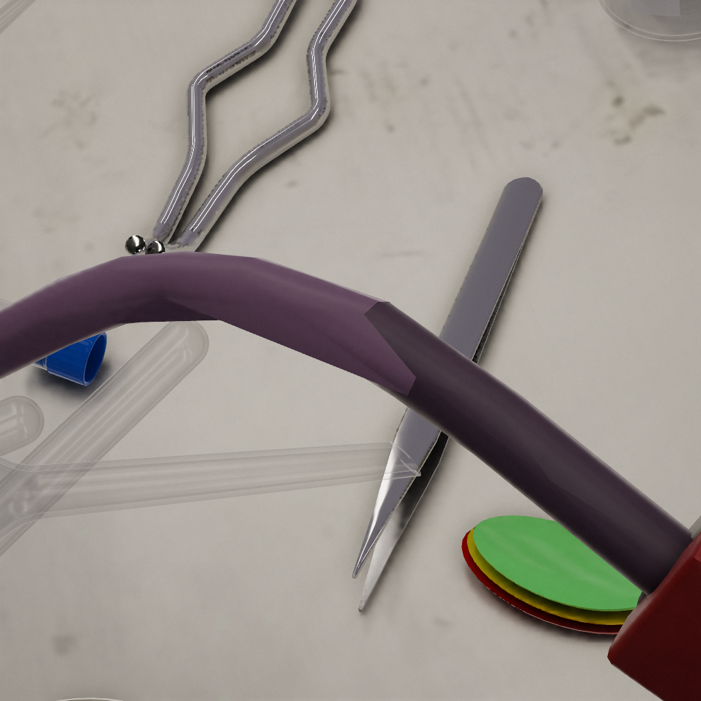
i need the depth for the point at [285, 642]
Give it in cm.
By my estimate, the point at [285, 642] is 56.0 centimetres from the camera.
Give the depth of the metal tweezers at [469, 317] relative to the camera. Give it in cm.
Relative to the camera, the metal tweezers at [469, 317] sit at a depth of 60.4 centimetres.
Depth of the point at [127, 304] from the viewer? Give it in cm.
Along the camera's viewing axis, the point at [127, 304] is 25.8 centimetres out.
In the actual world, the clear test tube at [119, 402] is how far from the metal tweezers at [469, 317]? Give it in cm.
The clear test tube at [119, 402] and the metal tweezers at [469, 317] are 7.9 centimetres apart.
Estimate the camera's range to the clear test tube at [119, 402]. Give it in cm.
In this image, the depth of the clear test tube at [119, 402] is roughly 59.4 centimetres.
